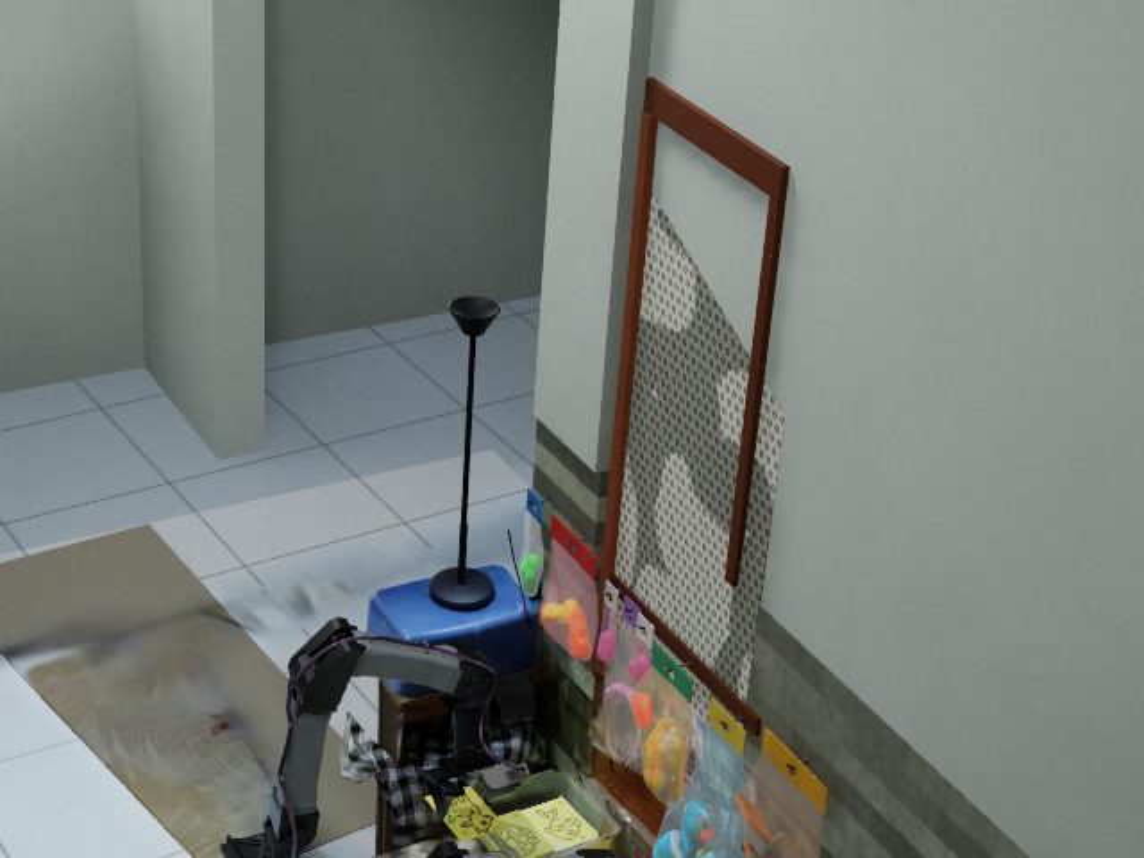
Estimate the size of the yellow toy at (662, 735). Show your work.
True size: about 24.2 cm
Edges: (662, 649), (662, 802)
Size in pixels = 802 - 649 = 153 px
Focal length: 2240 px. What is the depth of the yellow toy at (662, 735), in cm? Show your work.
Depth = focal length * true size / size in pixels = 2240 * 24.2 / 153 = 354.3 cm
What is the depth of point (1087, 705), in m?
2.580
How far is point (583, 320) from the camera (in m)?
3.417
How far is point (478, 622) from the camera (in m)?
3.625
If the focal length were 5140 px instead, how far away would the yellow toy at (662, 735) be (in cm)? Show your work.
Depth = focal length * true size / size in pixels = 5140 * 24.2 / 153 = 813.0 cm
